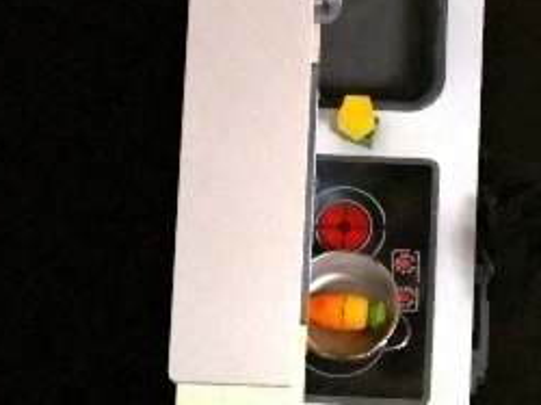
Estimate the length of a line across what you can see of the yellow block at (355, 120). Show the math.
Actual size ≈ 4.8 cm
Edge pixels: (355, 95), (355, 140)
Apparent size = 140 - 95 = 45 px
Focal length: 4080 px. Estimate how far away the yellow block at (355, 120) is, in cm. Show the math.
Depth = focal length · actual size / apparent size = 4080 · 4.8 / 45 = 435.2 cm
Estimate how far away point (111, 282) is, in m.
4.97
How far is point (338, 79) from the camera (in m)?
4.53
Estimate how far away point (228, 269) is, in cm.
398.2
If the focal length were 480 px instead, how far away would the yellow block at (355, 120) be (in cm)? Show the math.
Depth = focal length · actual size / apparent size = 480 · 4.8 / 45 = 51.2 cm
